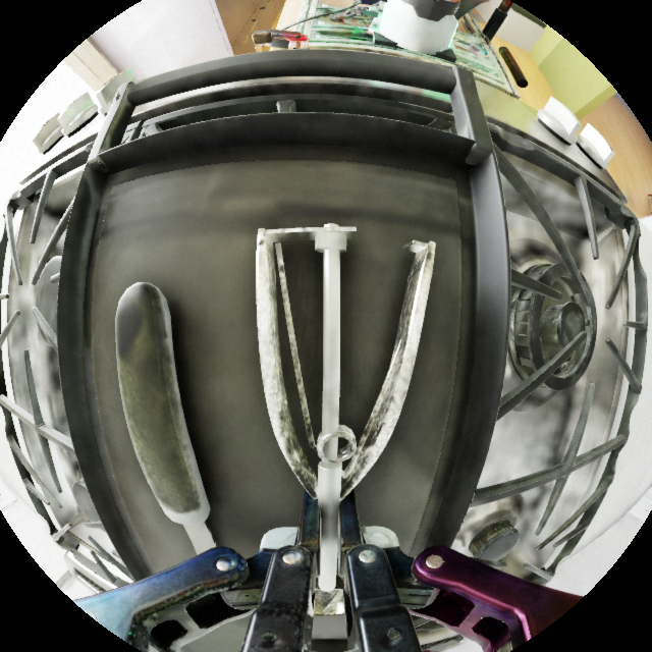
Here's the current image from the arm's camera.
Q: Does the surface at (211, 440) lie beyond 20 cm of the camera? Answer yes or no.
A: No
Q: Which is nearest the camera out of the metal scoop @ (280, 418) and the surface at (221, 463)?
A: The metal scoop @ (280, 418)
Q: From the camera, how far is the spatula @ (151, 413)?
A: 8.2 cm
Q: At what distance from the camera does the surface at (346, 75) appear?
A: 9.3 cm
